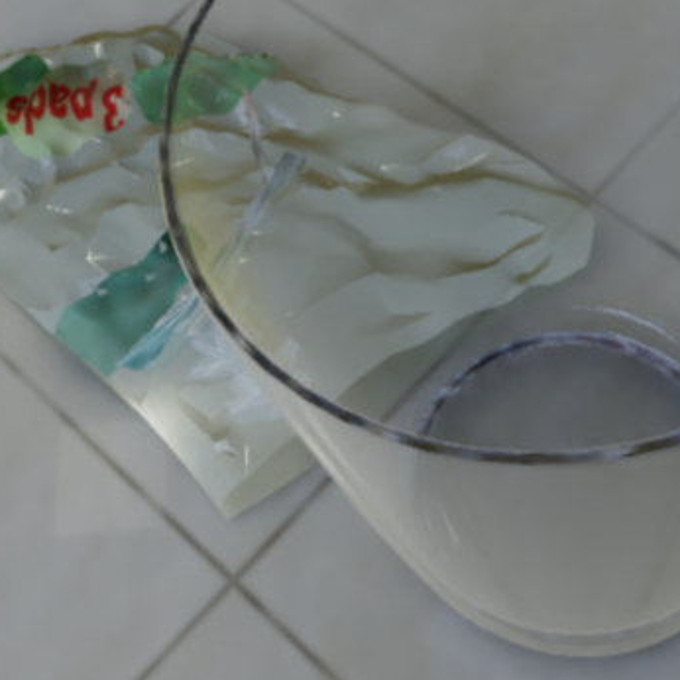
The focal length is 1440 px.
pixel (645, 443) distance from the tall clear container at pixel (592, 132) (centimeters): 10.1
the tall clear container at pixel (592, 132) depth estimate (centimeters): 23.4
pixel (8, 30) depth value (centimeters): 35.3
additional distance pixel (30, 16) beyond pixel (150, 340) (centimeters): 7.9
